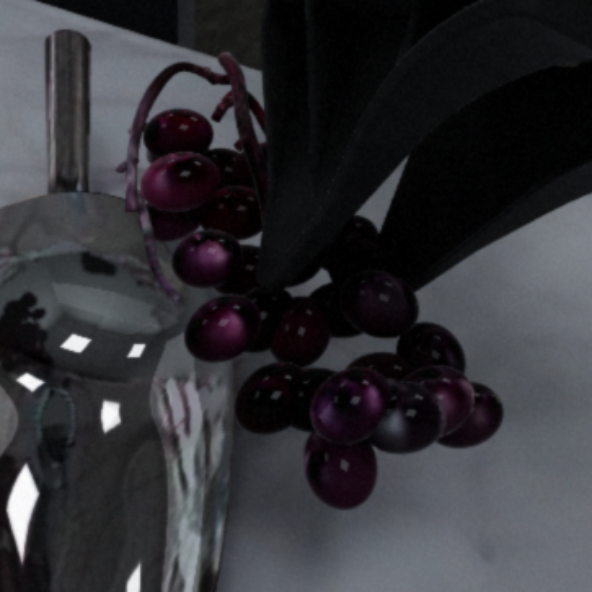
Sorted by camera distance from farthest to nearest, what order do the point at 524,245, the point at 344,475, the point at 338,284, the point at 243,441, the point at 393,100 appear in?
the point at 524,245, the point at 243,441, the point at 338,284, the point at 344,475, the point at 393,100

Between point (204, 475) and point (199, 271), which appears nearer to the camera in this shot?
point (199, 271)

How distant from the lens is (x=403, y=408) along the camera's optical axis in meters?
0.186

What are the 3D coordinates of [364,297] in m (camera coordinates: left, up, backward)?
(-0.018, 0.000, -0.195)

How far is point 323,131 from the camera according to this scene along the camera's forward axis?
0.607 feet

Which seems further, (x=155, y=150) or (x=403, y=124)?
(x=155, y=150)

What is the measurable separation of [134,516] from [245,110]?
5.41 inches

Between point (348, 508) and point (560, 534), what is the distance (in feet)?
0.423

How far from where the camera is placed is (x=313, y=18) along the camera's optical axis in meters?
0.175

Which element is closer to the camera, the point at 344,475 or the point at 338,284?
the point at 344,475

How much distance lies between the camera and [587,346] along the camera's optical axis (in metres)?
0.341

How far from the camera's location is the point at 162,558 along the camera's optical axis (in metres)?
0.247

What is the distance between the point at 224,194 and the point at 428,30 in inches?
4.52

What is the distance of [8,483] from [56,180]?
4.37 inches

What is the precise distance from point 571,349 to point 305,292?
12.0 cm

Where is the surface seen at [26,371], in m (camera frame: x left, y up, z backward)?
(0.102, -0.028, -0.296)

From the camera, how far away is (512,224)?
0.194 m

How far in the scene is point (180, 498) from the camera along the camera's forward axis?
0.841 feet

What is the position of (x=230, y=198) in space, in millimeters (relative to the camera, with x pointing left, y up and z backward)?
(21, 32, -246)

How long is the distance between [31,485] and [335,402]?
0.131 m

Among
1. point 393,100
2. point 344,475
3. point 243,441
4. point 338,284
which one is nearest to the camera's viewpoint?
point 393,100

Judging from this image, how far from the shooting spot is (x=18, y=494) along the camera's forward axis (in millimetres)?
259

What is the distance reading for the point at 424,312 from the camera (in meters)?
0.344
